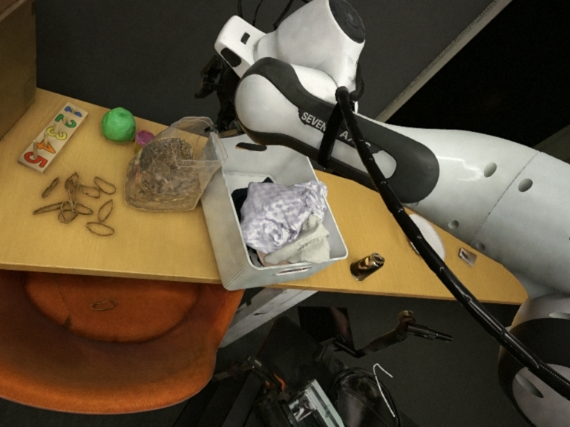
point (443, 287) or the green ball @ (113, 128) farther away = point (443, 287)
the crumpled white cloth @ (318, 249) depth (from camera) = 765 mm
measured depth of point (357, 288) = 1032 mm
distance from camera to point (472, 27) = 879 mm
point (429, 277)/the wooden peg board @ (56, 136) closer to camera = the wooden peg board @ (56, 136)
